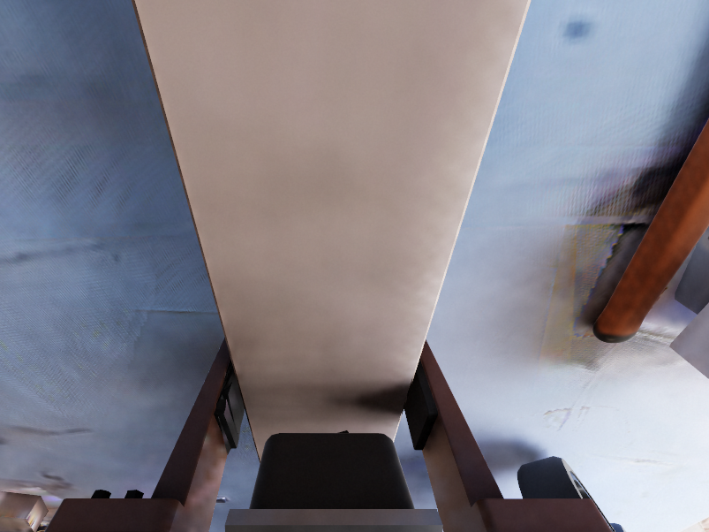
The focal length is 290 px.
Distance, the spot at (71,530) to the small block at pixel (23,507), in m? 0.533 m
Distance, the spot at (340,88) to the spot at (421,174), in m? 0.023 m
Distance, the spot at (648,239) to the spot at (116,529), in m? 0.262 m
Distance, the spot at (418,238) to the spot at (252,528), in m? 0.061 m
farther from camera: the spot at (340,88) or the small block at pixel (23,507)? The small block at pixel (23,507)
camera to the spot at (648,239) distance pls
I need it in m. 0.188 m
